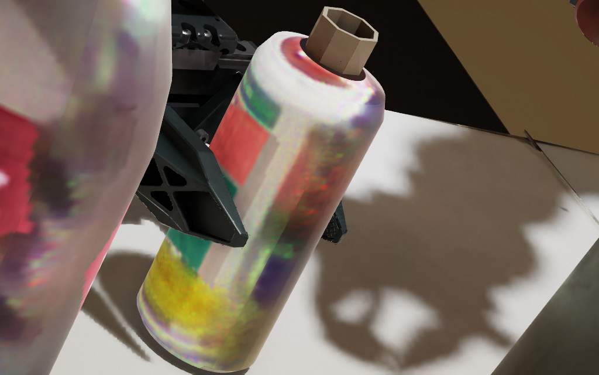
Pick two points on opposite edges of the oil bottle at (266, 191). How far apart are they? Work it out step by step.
Physical span ≈ 12.6 cm
Opposite edges: (182, 360), (355, 14)
Span in pixels = √((355 - 182)² + (360 - 14)²) = 387 px
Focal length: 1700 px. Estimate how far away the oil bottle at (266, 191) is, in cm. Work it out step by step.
Distance = focal length × physical span / span in pixels = 1700 × 12.6 / 387 = 55.3 cm
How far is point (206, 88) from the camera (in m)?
0.596
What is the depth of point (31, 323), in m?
0.394
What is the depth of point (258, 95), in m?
0.525
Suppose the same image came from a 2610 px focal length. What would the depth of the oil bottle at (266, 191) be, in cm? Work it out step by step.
Distance = focal length × physical span / span in pixels = 2610 × 12.6 / 387 = 85.0 cm
